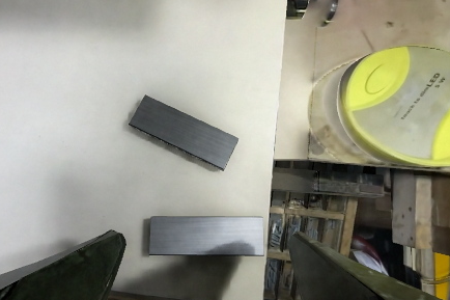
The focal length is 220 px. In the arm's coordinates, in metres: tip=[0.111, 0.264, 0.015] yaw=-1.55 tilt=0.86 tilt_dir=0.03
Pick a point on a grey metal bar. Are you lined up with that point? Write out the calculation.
Grey metal bar: pixel (214, 235)
Spot straight below the gripper: (208, 224)
Gap right in the image ≈ 0.003 m
Gap up in the image ≈ -0.006 m
Image right, in the arm's axes = (cos(yaw), sin(yaw)) = (cos(-1.55), sin(-1.55)) = (0.021, -1.000)
Image up, in the arm's axes = (-sin(yaw), cos(yaw)) = (1.000, 0.021)
Move = gap right × image right + gap up × image up = 0.003 × (0.021, -1.000) + (-0.006) × (1.000, 0.021) = (-0.006, -0.003) m
Goal = tip + move = (0.111, 0.264) + (-0.006, -0.003) = (0.105, 0.261) m
Length of the move = √((-0.006)² + (-0.003)²) = 0.007 m
Lined up (within 0.02 m)? 0.007 < 0.02, so yes
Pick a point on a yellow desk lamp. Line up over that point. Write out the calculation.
Yellow desk lamp: pixel (432, 127)
Spot straight below the gripper: (208, 224)
Gap right in the image ≈ 0.237 m
Gap up in the image ≈ 0.097 m
Image right, in the arm's axes = (cos(yaw), sin(yaw)) = (cos(-1.55), sin(-1.55)) = (0.021, -1.000)
Image up, in the arm's axes = (-sin(yaw), cos(yaw)) = (1.000, 0.021)
Move = gap right × image right + gap up × image up = 0.237 × (0.021, -1.000) + 0.097 × (1.000, 0.021) = (0.102, -0.235) m
Goal = tip + move = (0.111, 0.264) + (0.102, -0.235) = (0.213, 0.029) m
Length of the move = √(0.102² + (-0.235)²) = 0.256 m
Lined up before the move (within 0.02 m)? 0.256 ≥ 0.02, so no
